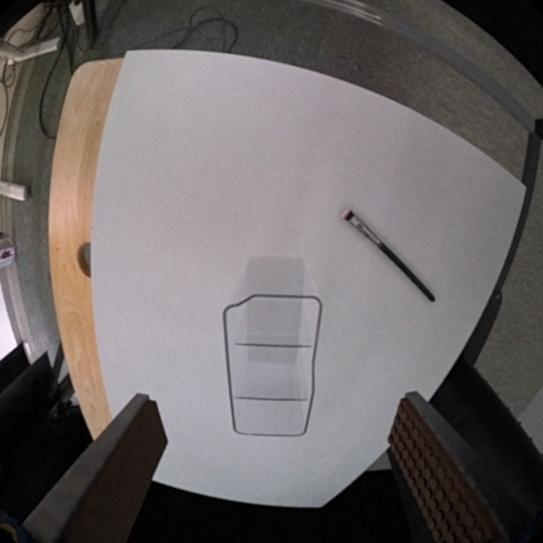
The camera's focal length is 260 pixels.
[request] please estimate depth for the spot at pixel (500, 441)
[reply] 26.0cm
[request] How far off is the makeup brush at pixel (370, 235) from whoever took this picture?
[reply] 22.4cm
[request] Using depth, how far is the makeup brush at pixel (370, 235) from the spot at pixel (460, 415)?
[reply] 47.8cm
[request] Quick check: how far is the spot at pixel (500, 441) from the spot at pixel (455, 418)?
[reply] 12.6cm
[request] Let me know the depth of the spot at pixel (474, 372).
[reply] 43.9cm
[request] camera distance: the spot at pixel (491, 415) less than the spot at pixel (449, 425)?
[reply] no
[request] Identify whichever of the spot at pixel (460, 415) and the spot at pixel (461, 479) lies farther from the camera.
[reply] the spot at pixel (460, 415)
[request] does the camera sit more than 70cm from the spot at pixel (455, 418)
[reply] no
